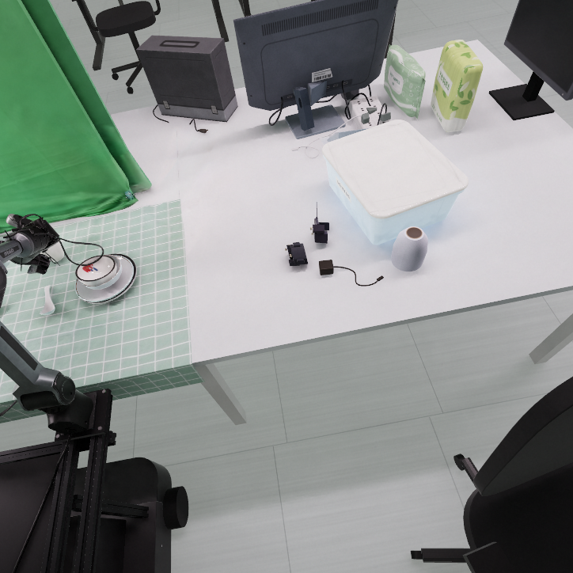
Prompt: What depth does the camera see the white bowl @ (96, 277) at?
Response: The white bowl @ (96, 277) sits about 110.6 centimetres away.

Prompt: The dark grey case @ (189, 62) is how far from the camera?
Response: Somewhere near 142.5 centimetres.

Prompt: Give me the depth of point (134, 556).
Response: About 111.5 centimetres from the camera.

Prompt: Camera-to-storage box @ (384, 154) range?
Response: Approximately 113.6 centimetres.

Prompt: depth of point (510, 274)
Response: It's about 101.1 centimetres away.

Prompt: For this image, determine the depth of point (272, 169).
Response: Around 137.2 centimetres.

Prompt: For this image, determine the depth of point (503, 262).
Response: The depth is 103.6 centimetres.

